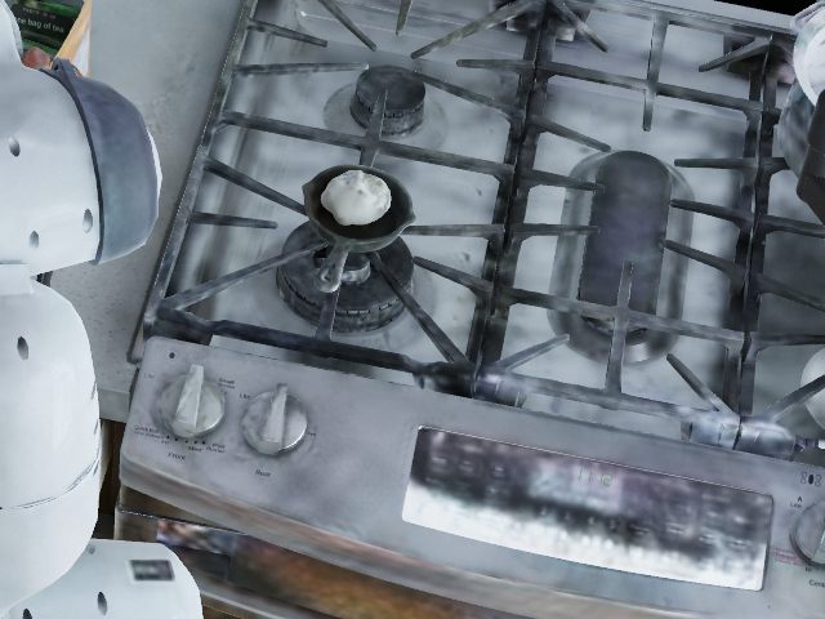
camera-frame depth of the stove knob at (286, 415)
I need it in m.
2.07
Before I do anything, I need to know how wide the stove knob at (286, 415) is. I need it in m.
0.05
